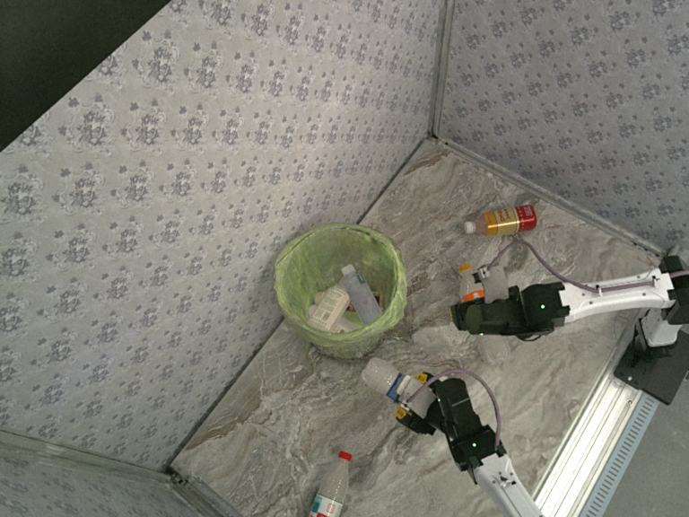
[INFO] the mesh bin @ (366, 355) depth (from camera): 1.41 meters
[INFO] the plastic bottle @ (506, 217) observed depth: 1.48 meters
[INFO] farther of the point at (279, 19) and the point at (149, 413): the point at (149, 413)
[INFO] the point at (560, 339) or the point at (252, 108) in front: the point at (252, 108)
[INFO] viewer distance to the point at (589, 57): 1.21 meters
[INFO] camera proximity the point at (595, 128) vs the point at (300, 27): the point at (300, 27)
